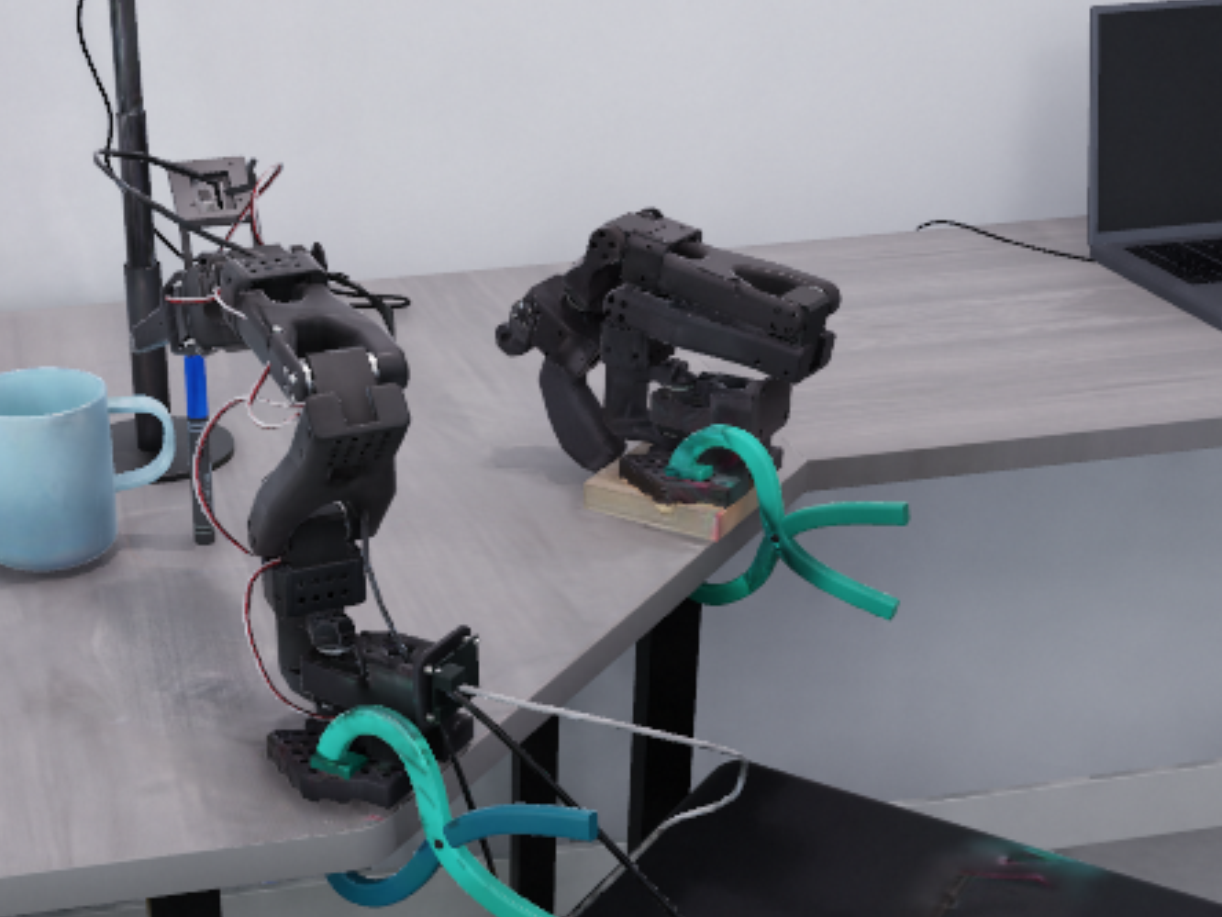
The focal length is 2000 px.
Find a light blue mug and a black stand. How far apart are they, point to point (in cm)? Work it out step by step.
Light blue mug: at (39, 452), depth: about 126.0 cm
Black stand: at (136, 122), depth: about 136.5 cm
Offset in the image plane: about 24.2 cm
Depth offset = 136.5 - 126.0 = 10.5 cm
Total distance = sqrt(offset in the image plane^2 + depth offset^2) = sqrt(24.2^2 + 10.5^2) = 26.4 cm
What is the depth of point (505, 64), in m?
1.786
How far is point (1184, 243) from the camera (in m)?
1.806
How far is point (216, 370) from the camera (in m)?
1.646
